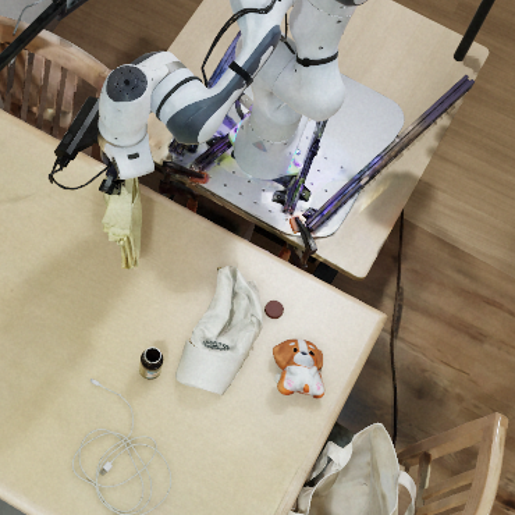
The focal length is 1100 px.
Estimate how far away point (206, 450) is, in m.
2.239
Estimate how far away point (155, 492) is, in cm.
219.4
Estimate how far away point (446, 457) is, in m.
3.050
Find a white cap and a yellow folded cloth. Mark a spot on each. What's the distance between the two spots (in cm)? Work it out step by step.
White cap: pixel (235, 306), depth ≈ 234.8 cm
Yellow folded cloth: pixel (120, 230), depth ≈ 213.8 cm
Offset across the image ≈ 29.4 cm
Depth offset = 234.8 − 213.8 = 21.0 cm
Total distance = √(offset across the image² + depth offset²) = √(29.4² + 21.0²) = 36.1 cm
